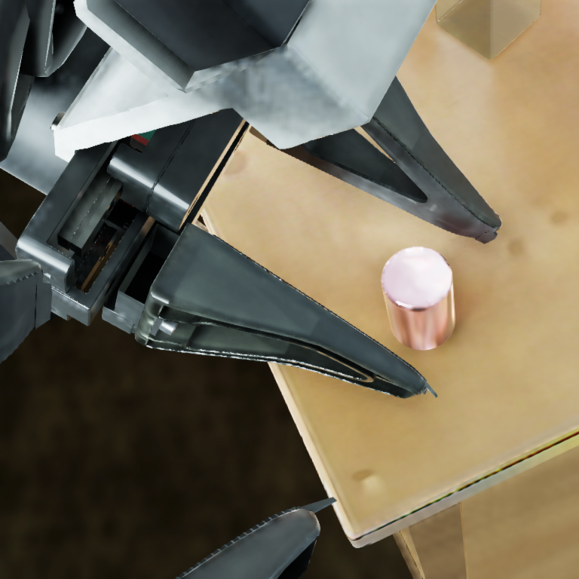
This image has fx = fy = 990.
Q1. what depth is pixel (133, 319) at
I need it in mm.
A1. Roughly 254 millimeters

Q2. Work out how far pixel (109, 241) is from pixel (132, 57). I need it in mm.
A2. Roughly 98 millimeters

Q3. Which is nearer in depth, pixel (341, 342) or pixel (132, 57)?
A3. Pixel (132, 57)

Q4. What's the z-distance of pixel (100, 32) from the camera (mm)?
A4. Roughly 171 millimeters

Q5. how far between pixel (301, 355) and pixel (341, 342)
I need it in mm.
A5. Roughly 26 millimeters

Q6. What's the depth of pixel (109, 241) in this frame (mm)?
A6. Roughly 265 millimeters

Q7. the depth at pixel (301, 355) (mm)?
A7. Roughly 262 millimeters

